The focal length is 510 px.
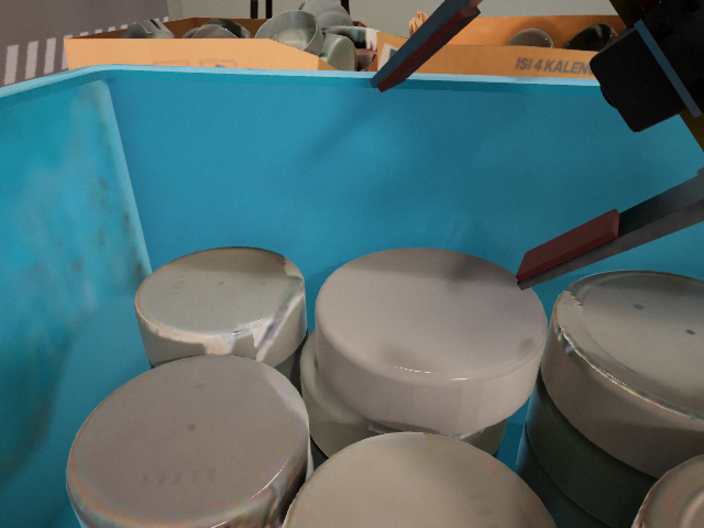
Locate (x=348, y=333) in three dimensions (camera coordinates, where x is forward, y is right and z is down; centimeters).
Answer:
(23.8, -0.2, 3.2)

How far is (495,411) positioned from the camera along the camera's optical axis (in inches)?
9.06

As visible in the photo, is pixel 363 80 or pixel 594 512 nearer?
pixel 594 512

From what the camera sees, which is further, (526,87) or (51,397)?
(51,397)

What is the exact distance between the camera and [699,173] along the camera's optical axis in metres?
0.188

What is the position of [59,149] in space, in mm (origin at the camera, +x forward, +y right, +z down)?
(280, -159, -62)

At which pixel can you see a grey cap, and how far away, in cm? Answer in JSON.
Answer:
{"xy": [436, 315], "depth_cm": 25.1}

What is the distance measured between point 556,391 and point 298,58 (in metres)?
0.597

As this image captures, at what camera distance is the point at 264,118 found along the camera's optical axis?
0.299m

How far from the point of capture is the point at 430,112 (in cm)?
27.7

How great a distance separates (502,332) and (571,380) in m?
0.035

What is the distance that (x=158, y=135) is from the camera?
0.319 metres

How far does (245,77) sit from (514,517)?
9.84 inches

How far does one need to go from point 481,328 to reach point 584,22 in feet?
3.176

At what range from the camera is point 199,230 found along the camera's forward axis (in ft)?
1.143

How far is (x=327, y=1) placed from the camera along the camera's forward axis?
0.879 m

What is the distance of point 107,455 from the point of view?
198 mm

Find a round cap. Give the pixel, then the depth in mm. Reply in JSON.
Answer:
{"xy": [227, 30], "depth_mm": 702}

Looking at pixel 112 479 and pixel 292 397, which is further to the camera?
pixel 292 397
